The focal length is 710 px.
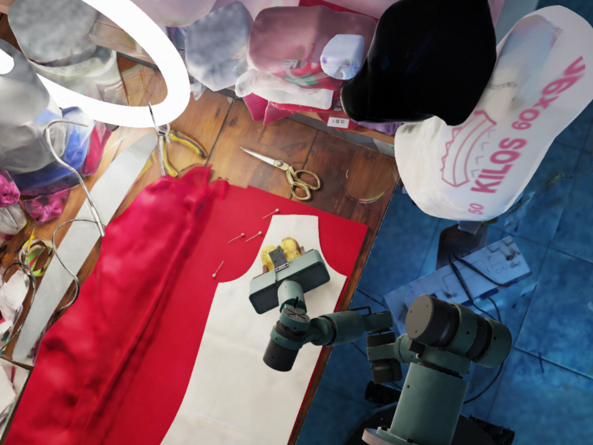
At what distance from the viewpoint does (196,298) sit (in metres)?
1.53

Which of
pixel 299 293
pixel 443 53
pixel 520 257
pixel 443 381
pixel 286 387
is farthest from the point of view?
pixel 520 257

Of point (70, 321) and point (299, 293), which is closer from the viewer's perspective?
point (299, 293)

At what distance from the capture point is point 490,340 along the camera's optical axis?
1169 millimetres

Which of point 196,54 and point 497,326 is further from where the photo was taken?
point 196,54

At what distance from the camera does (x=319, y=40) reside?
1254 mm

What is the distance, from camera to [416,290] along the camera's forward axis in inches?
79.91

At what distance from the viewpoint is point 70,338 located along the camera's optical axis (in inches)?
59.42

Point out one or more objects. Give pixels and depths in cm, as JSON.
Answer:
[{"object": "large red fabric", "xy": [123, 384], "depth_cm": 150.9}, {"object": "long silver metal strip", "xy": [115, 189], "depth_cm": 156.1}, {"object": "big white bag", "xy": [542, 45], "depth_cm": 122.1}]

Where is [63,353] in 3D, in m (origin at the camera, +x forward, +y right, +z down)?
(1.517, -0.495, 0.278)

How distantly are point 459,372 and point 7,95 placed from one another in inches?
40.44

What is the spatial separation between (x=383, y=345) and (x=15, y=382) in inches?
31.27

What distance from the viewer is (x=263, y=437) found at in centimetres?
146.4

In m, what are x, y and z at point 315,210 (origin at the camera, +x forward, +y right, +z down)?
(1.541, 0.041, -0.026)

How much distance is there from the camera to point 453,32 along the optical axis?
3.844 feet

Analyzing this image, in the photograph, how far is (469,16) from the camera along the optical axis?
1.18 m

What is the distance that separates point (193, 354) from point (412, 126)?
65.5 cm

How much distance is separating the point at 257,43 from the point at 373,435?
70.1 centimetres
